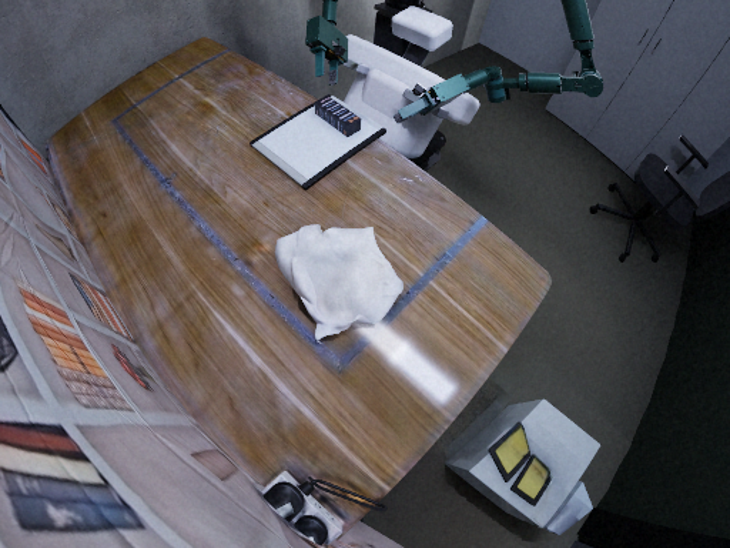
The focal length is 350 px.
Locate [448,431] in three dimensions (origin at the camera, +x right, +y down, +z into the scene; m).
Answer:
(0.357, 0.674, 1.359)

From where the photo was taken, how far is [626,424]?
1377 millimetres

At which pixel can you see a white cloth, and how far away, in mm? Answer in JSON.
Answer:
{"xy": [340, 288], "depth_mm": 647}

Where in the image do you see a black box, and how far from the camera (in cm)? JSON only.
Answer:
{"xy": [335, 109], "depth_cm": 80.7}

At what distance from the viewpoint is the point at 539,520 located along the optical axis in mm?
939

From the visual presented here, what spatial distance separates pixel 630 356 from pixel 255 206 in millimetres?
2020

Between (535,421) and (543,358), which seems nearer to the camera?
(535,421)

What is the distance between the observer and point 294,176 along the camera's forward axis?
75.7cm

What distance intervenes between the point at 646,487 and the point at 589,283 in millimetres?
1156

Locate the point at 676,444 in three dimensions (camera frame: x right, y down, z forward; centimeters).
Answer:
(144.0, 78.8, 101.3)

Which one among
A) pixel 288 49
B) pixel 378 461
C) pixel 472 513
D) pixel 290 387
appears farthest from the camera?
pixel 288 49

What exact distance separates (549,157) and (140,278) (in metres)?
2.427

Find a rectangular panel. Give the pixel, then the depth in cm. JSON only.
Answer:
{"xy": [315, 143], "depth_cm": 80.4}

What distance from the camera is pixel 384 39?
1.027 metres

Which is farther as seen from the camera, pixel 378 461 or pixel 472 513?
pixel 472 513

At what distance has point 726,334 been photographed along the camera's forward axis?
1089 millimetres

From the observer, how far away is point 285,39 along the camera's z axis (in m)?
1.370

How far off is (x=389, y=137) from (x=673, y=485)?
182.6 centimetres

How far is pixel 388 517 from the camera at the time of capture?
3.911 feet

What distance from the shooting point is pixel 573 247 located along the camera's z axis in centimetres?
179.8
